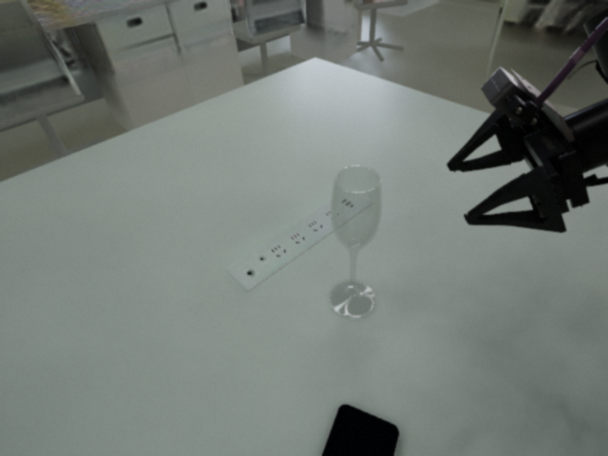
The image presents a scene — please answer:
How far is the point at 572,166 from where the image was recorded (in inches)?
12.28

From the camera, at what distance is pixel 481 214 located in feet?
1.165

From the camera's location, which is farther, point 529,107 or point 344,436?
point 344,436

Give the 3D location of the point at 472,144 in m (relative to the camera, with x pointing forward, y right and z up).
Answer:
(0.411, 0.189, 0.093)

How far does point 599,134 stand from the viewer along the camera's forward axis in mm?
320

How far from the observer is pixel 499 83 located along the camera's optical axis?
32.4 cm

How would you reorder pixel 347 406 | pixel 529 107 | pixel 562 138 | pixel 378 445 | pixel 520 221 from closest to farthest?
pixel 529 107
pixel 562 138
pixel 520 221
pixel 378 445
pixel 347 406

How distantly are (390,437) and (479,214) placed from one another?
250 millimetres

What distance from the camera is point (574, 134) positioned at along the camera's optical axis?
0.329 m

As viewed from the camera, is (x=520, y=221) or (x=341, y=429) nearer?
(x=520, y=221)

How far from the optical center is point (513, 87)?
31.1 cm

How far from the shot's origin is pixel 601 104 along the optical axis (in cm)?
32.7

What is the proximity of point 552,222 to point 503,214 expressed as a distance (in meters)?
0.041

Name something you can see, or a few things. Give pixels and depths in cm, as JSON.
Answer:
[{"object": "clear stemmed glass", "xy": [357, 228], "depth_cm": 39.2}]

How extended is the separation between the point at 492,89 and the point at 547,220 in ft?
0.424

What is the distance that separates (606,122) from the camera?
0.318 m

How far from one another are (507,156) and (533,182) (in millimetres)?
121

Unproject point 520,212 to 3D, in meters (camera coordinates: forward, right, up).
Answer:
(0.355, 0.210, 0.015)
